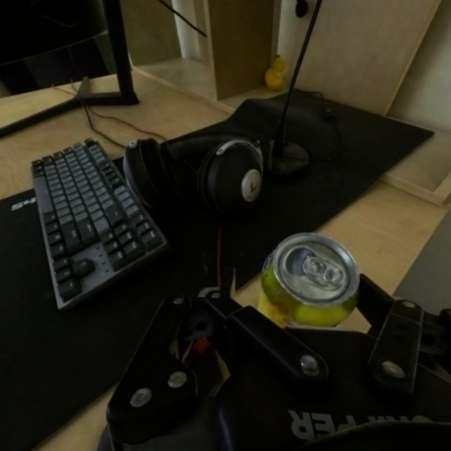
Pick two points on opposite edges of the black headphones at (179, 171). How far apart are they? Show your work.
Real size ≈ 18.2 cm
Opposite edges: (123, 168), (262, 176)
Size in the image = √((262 − 123)² + (176 − 168)²) = 139 px
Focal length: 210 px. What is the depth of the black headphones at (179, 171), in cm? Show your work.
Depth = focal length × real size / size in the image = 210 × 18.2 / 139 = 27.5 cm
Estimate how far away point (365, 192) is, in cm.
36.4
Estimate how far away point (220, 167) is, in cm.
25.8
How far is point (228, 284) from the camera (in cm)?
12.6
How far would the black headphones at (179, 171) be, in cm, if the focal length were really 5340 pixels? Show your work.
Depth = focal length × real size / size in the image = 5340 × 18.2 / 139 = 699.2 cm
